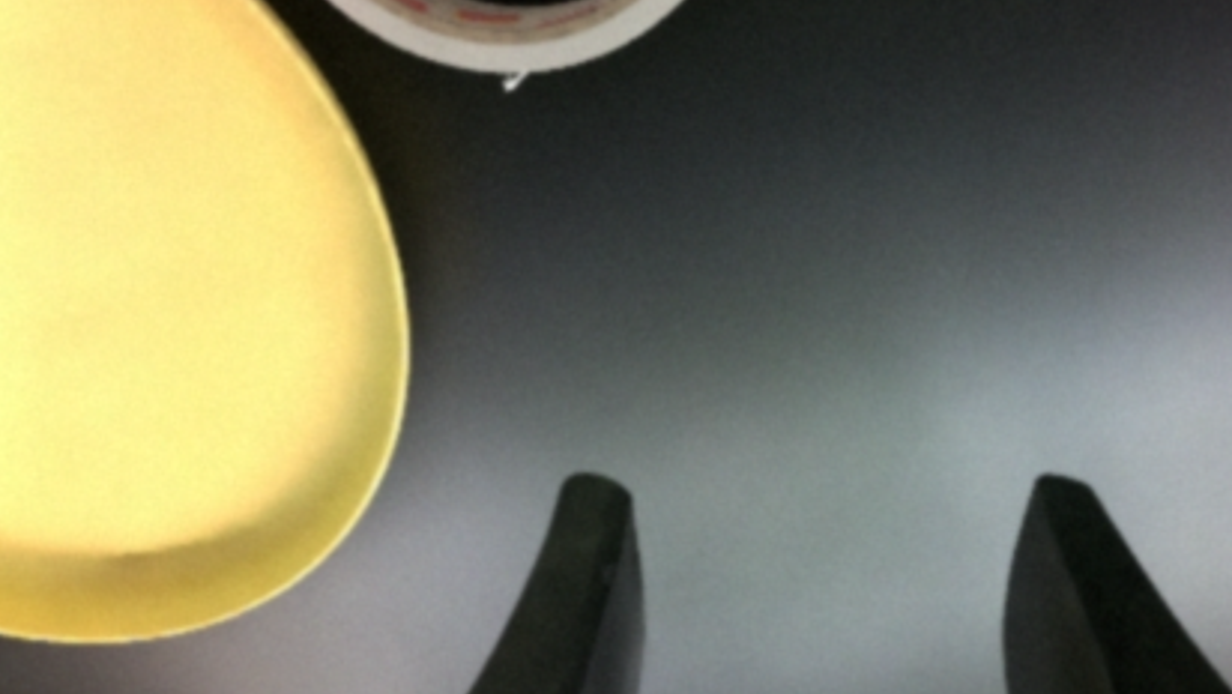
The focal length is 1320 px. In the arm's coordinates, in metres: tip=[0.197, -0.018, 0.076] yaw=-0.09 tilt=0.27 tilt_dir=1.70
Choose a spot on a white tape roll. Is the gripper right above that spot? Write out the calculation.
White tape roll: at (453, 37)
Where the gripper would land: (816, 87)
Offset right in the image ≈ -0.066 m
Offset up in the image ≈ 0.013 m
Image right, in the arm's axes = (cos(yaw), sin(yaw)) = (cos(-0.09), sin(-0.09)) = (0.996, -0.090)
Image up, in the arm's axes = (-sin(yaw), cos(yaw)) = (0.090, 0.996)
Move = offset right · image right + offset up · image up = -0.066 · (0.996, -0.090) + 0.013 · (0.090, 0.996) = (-0.065, 0.019) m
Goal = tip + move = (0.197, -0.018) + (-0.065, 0.019) = (0.132, 0.001) m
Length of the move = √((-0.065)² + 0.019²) = 0.068 m
Lined up (within 0.02 m)? 0.068 ≥ 0.02, so no
